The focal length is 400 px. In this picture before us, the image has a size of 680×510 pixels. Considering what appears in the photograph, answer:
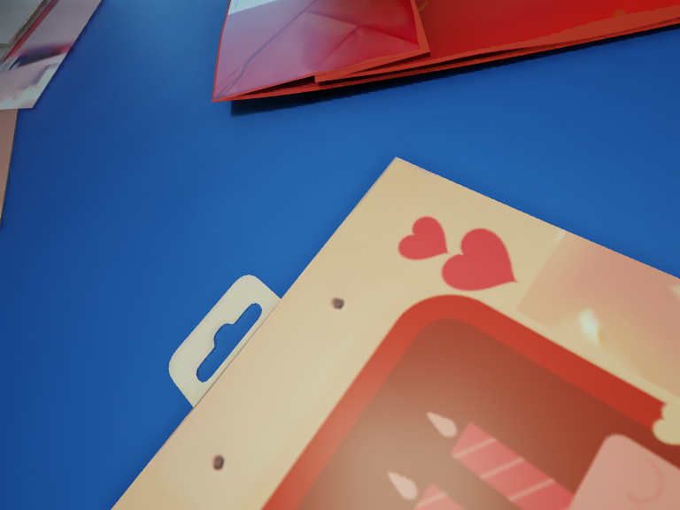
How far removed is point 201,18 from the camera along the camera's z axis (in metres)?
0.26

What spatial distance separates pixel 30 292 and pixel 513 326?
208mm

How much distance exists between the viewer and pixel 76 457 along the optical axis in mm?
145

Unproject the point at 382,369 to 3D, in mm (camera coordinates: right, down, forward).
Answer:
(13, 37, 128)

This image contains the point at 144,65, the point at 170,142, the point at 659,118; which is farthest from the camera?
the point at 144,65

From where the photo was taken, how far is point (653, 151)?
0.14 meters

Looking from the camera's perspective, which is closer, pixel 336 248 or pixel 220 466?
pixel 220 466

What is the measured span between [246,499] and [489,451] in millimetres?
73

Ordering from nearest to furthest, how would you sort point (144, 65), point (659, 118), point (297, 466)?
1. point (297, 466)
2. point (659, 118)
3. point (144, 65)

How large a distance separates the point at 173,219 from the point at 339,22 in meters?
0.12

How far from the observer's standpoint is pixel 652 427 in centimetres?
10.6

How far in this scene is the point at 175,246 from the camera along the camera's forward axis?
177mm

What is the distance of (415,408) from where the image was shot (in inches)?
4.76

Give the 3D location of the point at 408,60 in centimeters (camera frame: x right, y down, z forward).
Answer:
(3.0, -8.4, 17.2)

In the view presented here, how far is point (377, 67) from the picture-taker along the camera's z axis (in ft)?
0.57

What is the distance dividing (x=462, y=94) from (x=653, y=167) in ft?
0.25

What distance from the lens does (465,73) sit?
0.589 ft

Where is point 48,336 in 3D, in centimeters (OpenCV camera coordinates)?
(-12.6, 3.5, 17.2)

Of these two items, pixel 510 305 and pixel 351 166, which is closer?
pixel 510 305

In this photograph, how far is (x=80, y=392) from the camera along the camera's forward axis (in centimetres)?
15.6

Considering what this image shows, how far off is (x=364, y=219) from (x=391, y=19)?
9.8 cm

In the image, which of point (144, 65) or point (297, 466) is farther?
point (144, 65)
